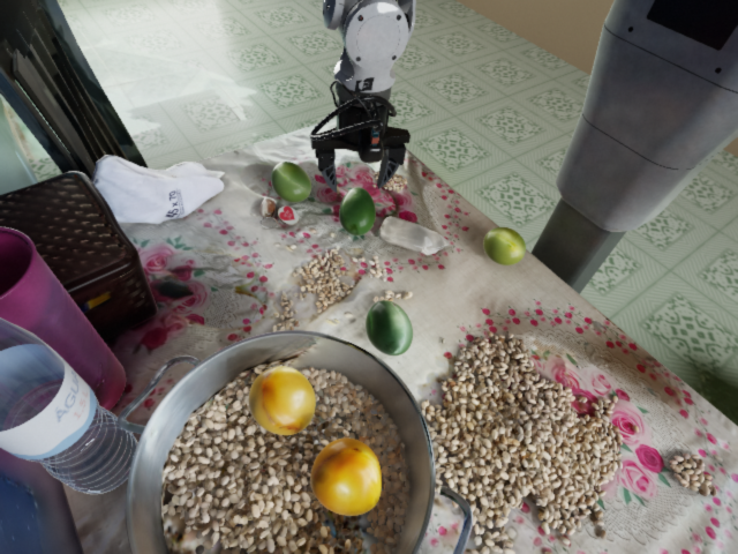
1. Depth of the dark brown basket seen at (103, 314) from the viewer?
57.8 centimetres.
2. Is the metal pot seen at (144, 507) less than 90 centimetres out from the lens?
Yes.
3. Compare the depth of the surface at (118, 163) and the surface at (412, 514); which is closer to the camera?
The surface at (412, 514).
